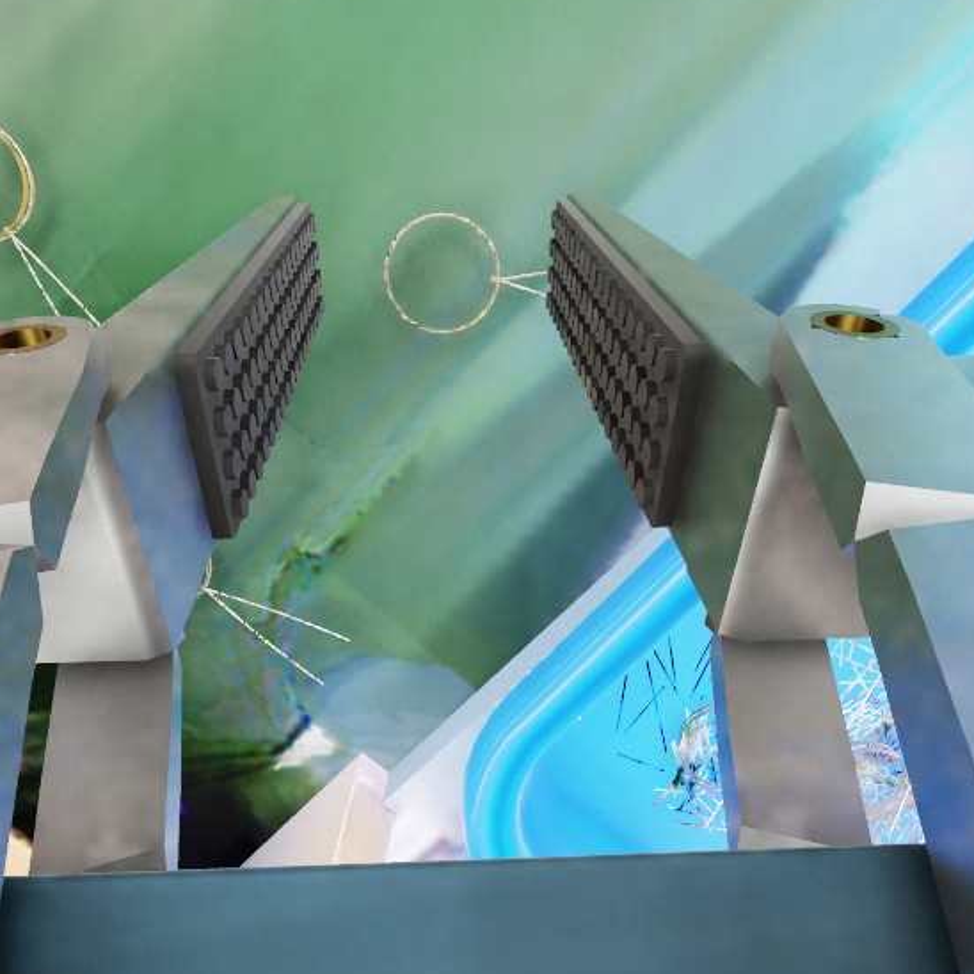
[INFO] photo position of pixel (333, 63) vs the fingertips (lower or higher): Higher.
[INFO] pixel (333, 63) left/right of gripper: Left.
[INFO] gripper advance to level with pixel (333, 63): 5.1 cm.
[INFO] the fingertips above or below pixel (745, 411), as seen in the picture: Above.
